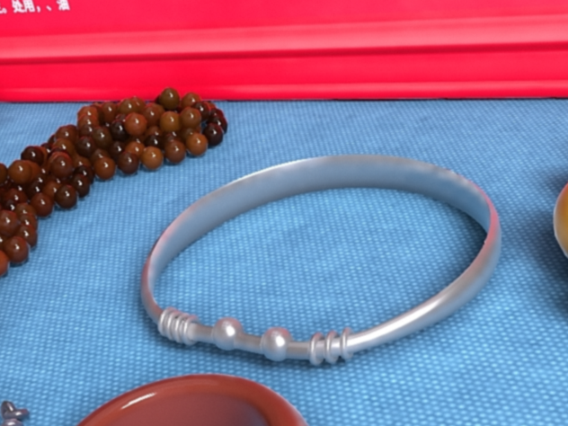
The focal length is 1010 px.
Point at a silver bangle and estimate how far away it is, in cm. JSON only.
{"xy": [192, 226], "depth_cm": 15.6}
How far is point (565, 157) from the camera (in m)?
0.163
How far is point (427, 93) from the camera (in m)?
0.192
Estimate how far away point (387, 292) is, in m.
0.136
